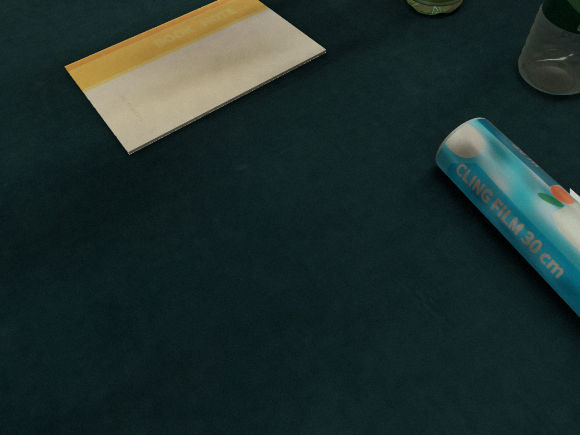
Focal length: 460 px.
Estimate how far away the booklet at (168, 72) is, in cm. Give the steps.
Actual size ~ 21.2 cm
Endpoints: (96, 111), (279, 15)
Size in the image = sqrt((279 - 96)**2 + (111 - 15)**2) = 207 px
Depth = focal length * actual size / size in the image = 460 * 21.2 / 207 = 47.1 cm
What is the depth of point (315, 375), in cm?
27.8
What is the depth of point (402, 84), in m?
0.424
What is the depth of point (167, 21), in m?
0.502
